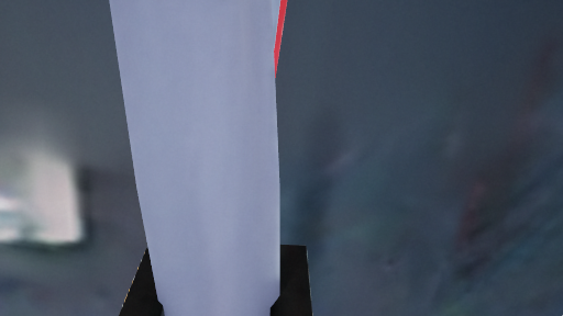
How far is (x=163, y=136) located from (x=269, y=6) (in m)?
0.022

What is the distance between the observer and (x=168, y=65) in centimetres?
8.3

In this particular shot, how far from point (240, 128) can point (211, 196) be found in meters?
0.011

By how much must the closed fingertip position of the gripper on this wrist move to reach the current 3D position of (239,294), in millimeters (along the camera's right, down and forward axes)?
(4, -5, -30)

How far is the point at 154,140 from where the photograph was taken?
9.0 centimetres

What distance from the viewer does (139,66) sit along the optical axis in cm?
8.5

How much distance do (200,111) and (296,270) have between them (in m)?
0.044

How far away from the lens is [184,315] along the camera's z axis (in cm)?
10.6

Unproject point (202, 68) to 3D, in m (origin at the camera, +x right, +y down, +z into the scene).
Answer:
(-0.010, -0.011, 0.083)

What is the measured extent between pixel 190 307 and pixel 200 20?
0.047 m

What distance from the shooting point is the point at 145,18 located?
0.080 m

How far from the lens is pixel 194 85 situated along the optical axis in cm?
8.4

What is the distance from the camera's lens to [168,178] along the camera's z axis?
3.62 inches

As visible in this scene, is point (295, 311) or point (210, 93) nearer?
point (210, 93)

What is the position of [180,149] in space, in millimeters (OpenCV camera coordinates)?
(-13, -1, 89)

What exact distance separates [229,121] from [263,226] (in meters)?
0.019

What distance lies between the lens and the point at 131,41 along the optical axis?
84 mm

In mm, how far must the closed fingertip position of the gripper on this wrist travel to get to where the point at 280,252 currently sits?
15

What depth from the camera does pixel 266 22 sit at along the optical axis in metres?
0.084

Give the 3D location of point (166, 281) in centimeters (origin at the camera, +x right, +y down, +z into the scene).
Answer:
(-1.8, 1.9, 10.4)

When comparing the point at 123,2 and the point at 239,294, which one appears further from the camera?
the point at 239,294
